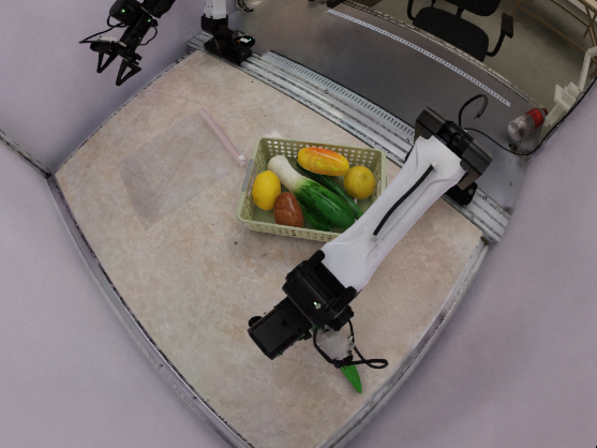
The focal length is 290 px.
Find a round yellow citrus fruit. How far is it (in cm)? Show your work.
Location: (360, 185)
Endpoints: (359, 166), (359, 199)
Apparent span = 199 - 166 = 33 px
Physical span: about 7.1 cm
Distance from the camera = focal length * physical span / apparent span = 290 * 7.1 / 33 = 62.4 cm
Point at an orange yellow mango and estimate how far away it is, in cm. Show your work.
Location: (307, 157)
Endpoints: (297, 156), (349, 166)
Apparent span = sqrt((349 - 297)^2 + (166 - 156)^2) = 53 px
Physical span: about 11.8 cm
Distance from the camera = focal length * physical span / apparent span = 290 * 11.8 / 53 = 64.6 cm
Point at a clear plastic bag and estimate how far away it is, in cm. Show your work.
Location: (179, 178)
Endpoints: (129, 198), (224, 134)
Apparent span = sqrt((224 - 129)^2 + (198 - 134)^2) = 115 px
Physical span: about 31.0 cm
Distance from the camera = focal length * physical span / apparent span = 290 * 31.0 / 115 = 78.2 cm
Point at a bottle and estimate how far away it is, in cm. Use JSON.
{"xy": [532, 121], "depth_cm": 58.3}
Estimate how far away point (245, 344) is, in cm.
54.7
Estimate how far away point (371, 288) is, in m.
0.557
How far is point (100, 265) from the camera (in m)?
0.707
